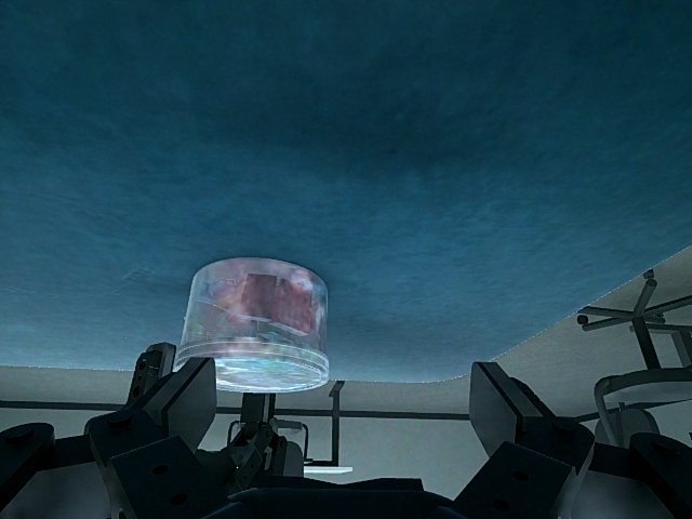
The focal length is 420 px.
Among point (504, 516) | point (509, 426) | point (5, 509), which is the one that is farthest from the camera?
point (509, 426)

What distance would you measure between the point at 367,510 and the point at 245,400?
28.1 centimetres

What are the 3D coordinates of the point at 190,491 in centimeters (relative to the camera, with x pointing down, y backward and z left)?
(3.7, -6.7, 2.5)

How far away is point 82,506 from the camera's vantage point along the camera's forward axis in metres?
0.090

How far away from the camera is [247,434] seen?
31.9 centimetres

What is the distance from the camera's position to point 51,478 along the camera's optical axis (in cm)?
8.7

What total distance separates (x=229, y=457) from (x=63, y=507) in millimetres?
211

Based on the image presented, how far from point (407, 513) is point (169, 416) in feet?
0.208

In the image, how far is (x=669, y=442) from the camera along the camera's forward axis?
88mm

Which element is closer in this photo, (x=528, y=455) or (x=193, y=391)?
(x=528, y=455)

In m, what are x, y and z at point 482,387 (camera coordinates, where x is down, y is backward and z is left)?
(0.039, -0.128, -0.042)

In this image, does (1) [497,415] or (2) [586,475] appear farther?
(1) [497,415]

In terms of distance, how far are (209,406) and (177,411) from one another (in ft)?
0.087

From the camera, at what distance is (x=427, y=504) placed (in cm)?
7.3

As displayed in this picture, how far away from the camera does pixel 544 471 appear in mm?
73

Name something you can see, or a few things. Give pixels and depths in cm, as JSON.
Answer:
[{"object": "clear jar", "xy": [242, 295], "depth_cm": 25.6}]

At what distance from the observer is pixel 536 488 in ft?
0.227

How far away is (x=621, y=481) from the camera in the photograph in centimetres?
8.7
